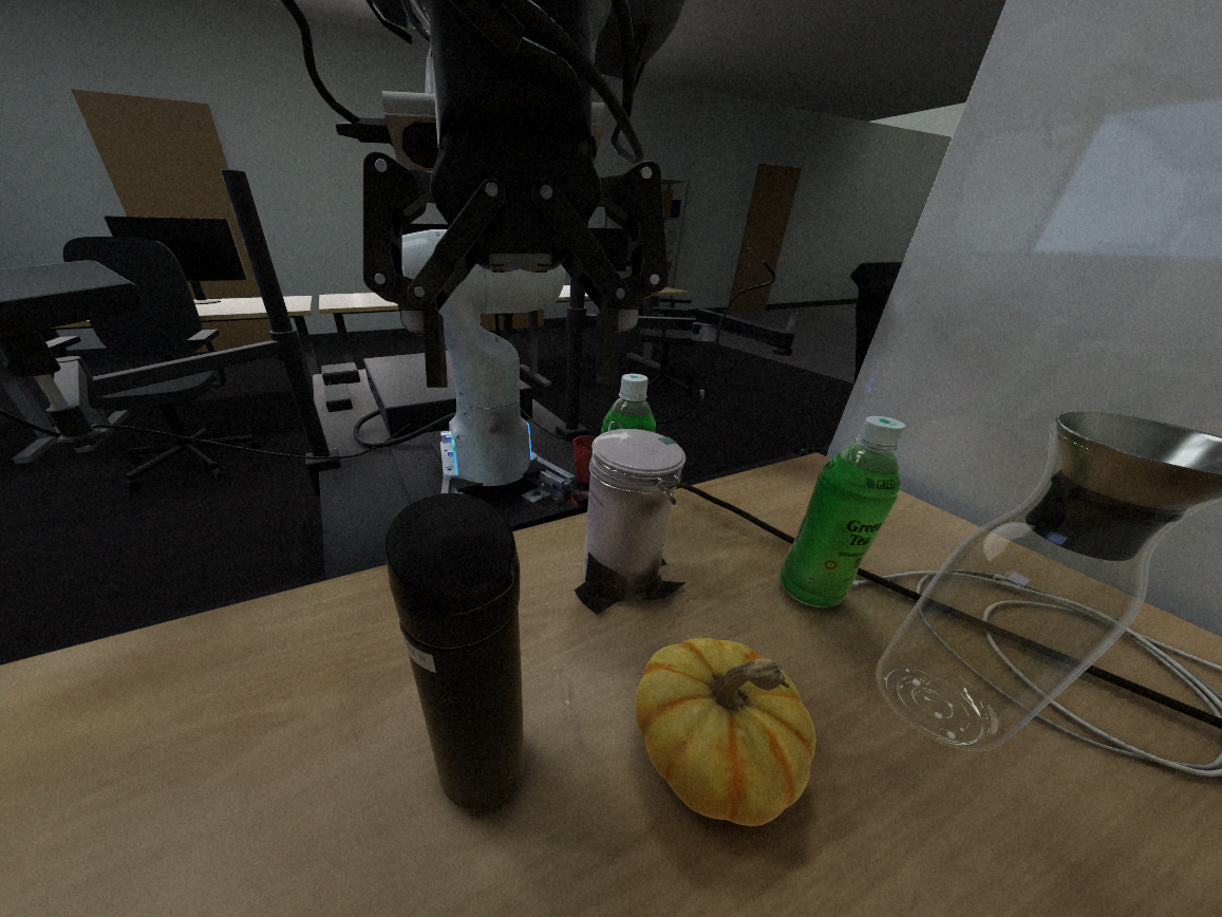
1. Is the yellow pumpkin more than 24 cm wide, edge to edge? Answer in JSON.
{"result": false}
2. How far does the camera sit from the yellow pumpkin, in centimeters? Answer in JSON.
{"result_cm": 26.1}
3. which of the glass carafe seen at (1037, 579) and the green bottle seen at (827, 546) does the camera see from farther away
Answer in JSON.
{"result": "green bottle"}
